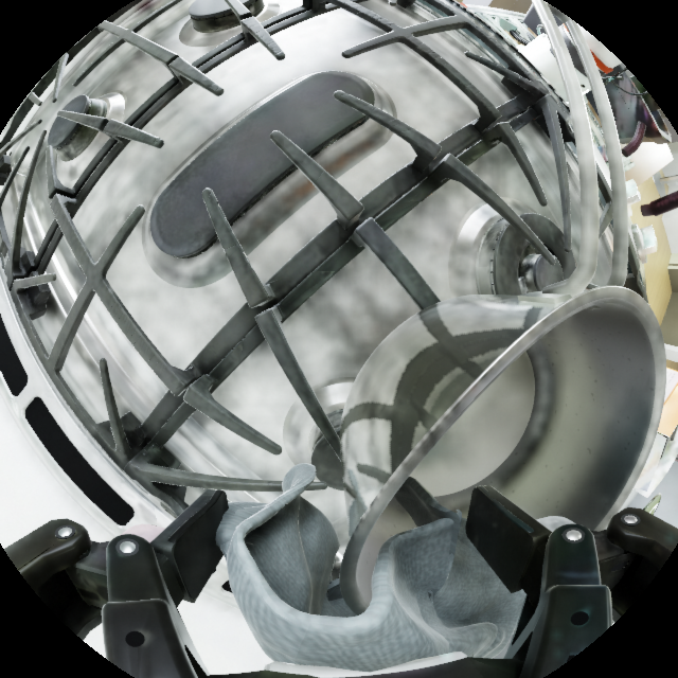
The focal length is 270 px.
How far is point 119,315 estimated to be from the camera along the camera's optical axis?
0.139 meters

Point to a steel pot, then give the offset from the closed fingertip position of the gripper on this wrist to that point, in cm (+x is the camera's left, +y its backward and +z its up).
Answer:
[442,411], offset (-1.9, 3.3, 4.7)

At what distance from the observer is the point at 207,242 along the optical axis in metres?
0.183

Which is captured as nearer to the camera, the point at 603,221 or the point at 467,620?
the point at 467,620

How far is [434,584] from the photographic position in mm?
72

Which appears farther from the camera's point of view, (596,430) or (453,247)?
(453,247)

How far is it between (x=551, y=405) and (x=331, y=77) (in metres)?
0.324

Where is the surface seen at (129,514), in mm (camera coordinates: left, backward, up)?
(176, -147, -147)

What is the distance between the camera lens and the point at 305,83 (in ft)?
0.532

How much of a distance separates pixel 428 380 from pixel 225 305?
0.191m

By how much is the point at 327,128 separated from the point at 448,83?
0.170 metres

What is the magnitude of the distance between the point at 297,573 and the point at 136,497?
0.176 metres

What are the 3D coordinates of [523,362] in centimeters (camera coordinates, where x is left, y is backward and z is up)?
(-12.5, -15.5, -1.6)

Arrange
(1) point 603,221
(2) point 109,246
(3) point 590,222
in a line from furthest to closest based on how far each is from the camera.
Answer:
1. (1) point 603,221
2. (2) point 109,246
3. (3) point 590,222

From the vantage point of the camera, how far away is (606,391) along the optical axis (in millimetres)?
103

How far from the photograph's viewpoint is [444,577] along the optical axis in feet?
0.233

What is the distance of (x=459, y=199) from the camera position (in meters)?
0.212

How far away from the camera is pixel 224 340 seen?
17.4cm
